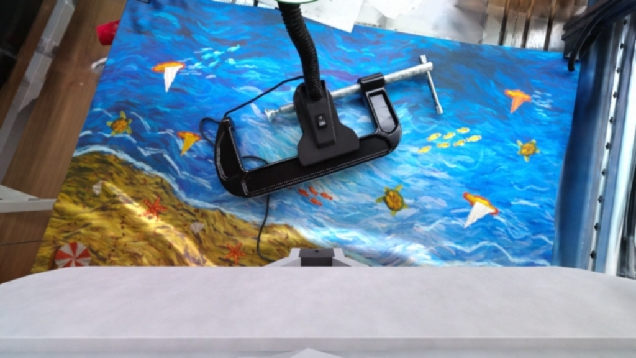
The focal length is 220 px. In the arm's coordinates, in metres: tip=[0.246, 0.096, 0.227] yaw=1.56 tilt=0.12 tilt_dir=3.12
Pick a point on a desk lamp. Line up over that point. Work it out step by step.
Desk lamp: at (316, 137)
Going straight down, the gripper lands at: (317, 221)
Gap right in the image ≈ -0.001 m
Gap up in the image ≈ 0.126 m
Image right, in the arm's axes = (cos(yaw), sin(yaw)) = (cos(1.56), sin(1.56)) = (0.011, 1.000)
Image up, in the arm's axes = (-sin(yaw), cos(yaw)) = (-1.000, 0.011)
Move = gap right × image right + gap up × image up = -0.001 × (0.011, 1.000) + 0.126 × (-1.000, 0.011) = (-0.126, 0.000) m
Target = tip + move = (0.246, 0.096) + (-0.126, 0.000) = (0.120, 0.096) m
Length of the move = √((-0.126)² + 0.000²) = 0.126 m
Lined up before the move (within 0.02 m)? 0.126 ≥ 0.02, so no
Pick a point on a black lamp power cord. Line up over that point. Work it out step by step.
Black lamp power cord: at (235, 109)
Going straight down, the gripper lands at: (317, 221)
Gap right in the image ≈ -0.129 m
Gap up in the image ≈ 0.180 m
Image right, in the arm's axes = (cos(yaw), sin(yaw)) = (cos(1.56), sin(1.56)) = (0.011, 1.000)
Image up, in the arm's axes = (-sin(yaw), cos(yaw)) = (-1.000, 0.011)
Move = gap right × image right + gap up × image up = -0.129 × (0.011, 1.000) + 0.180 × (-1.000, 0.011) = (-0.181, -0.127) m
Target = tip + move = (0.246, 0.096) + (-0.181, -0.127) = (0.065, -0.031) m
Length of the move = √((-0.181)² + (-0.127)²) = 0.221 m
Lined up before the move (within 0.02 m)? 0.221 ≥ 0.02, so no
